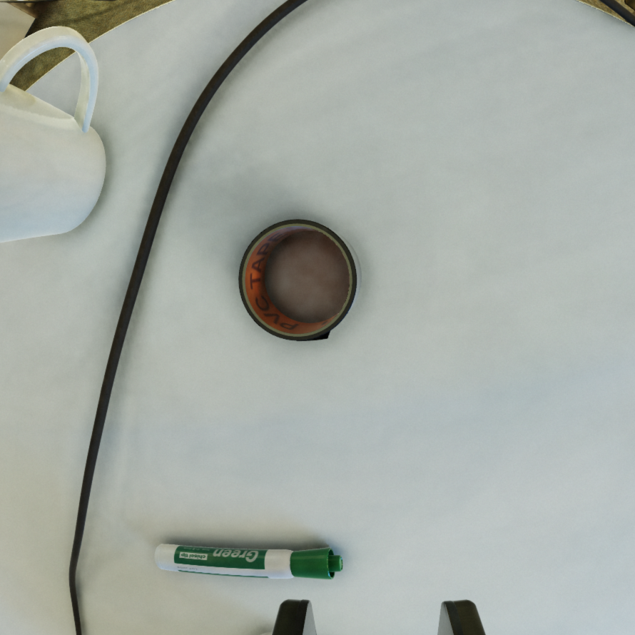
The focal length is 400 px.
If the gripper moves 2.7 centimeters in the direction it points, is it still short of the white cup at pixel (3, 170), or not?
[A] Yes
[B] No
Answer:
[A]
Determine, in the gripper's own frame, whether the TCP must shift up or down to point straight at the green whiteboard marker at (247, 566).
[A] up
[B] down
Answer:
[B]
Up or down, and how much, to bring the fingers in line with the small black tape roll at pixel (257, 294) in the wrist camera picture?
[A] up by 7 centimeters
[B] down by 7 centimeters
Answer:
[A]
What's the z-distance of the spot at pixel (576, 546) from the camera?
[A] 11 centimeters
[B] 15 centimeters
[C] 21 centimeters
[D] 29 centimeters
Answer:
[C]
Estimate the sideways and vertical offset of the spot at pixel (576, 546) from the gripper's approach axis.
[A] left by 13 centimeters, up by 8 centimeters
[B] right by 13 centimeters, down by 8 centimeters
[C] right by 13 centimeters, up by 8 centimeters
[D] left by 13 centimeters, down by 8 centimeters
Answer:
[B]
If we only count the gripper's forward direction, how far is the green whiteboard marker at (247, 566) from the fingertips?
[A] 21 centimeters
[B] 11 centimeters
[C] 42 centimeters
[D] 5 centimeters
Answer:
[B]
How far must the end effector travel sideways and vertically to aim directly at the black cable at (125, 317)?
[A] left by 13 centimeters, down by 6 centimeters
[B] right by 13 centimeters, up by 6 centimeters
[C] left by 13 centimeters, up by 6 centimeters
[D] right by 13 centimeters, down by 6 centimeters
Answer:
[C]
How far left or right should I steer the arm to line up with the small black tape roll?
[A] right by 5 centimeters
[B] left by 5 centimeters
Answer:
[B]
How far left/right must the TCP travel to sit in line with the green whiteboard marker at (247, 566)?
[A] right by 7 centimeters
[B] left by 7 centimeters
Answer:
[B]
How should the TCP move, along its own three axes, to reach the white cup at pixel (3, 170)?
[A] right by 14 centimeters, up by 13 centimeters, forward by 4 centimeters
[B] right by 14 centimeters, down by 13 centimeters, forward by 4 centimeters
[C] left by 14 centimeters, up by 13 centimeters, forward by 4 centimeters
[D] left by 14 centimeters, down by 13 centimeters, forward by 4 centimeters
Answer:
[C]
